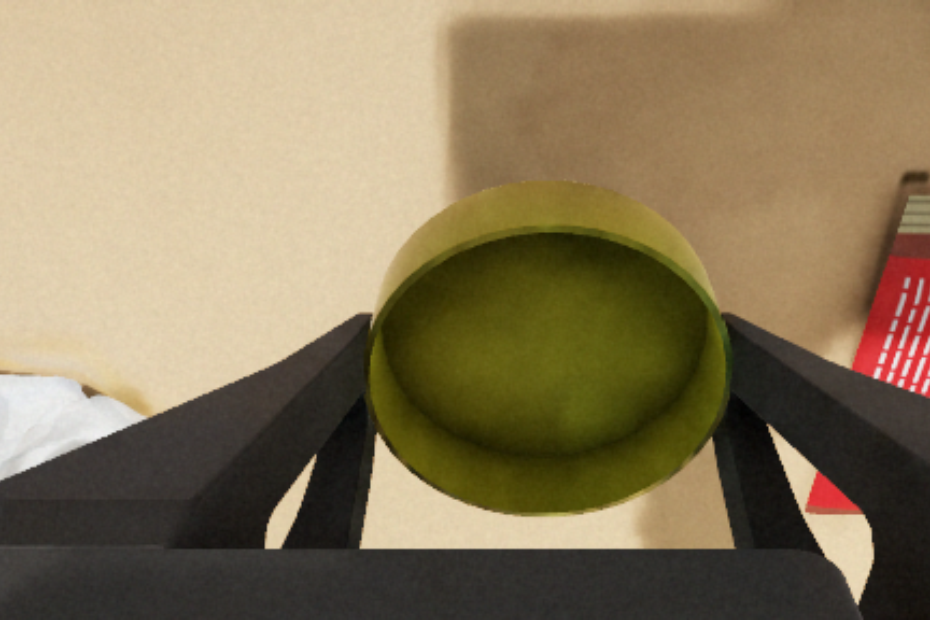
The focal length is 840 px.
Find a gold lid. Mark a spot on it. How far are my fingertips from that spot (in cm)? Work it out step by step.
Where the fingertips would meet: at (543, 345), depth ≈ 14.4 cm
Gold lid: at (478, 332), depth ≈ 14.2 cm
Ahead = object depth - fingertip depth = 14.2 - 14.4 = -0.2 cm
Right of the fingertips ≈ -1.1 cm
Down from the fingertips ≈ -0.2 cm
Distance = sqrt(ahead^2 + right^2 + down^2) = sqrt((-0.2)^2 + (-1.1)^2 + (-0.2)^2) = 1.1 cm
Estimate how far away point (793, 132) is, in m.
0.184
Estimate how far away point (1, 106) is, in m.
0.181
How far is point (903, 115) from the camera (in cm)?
18.1
